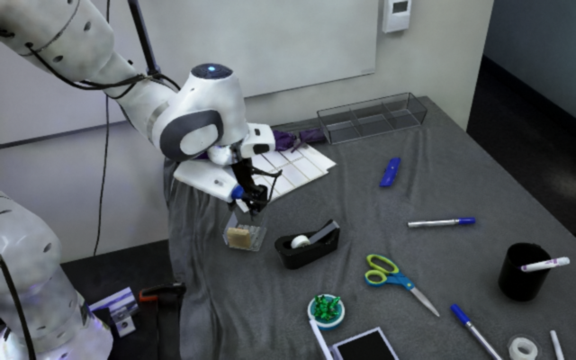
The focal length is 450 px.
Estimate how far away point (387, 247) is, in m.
1.07
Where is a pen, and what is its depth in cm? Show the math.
Position in the image: (412, 225)
Edge pixels: (406, 224), (458, 221)
Apparent size = sqrt((458 - 406)^2 + (224 - 221)^2) = 52 px
True size: about 12.7 cm
Depth = focal length * true size / apparent size = 450 * 12.7 / 52 = 109.9 cm
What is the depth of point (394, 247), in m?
1.07
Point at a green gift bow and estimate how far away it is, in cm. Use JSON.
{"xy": [323, 308], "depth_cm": 90.8}
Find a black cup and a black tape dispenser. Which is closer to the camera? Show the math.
Black cup: pixel (518, 283), depth: about 89.3 cm
Black tape dispenser: pixel (306, 248), depth: about 102.3 cm
Compare the depths: 89.3 < 102.3
Closer: black cup
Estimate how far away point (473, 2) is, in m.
1.41
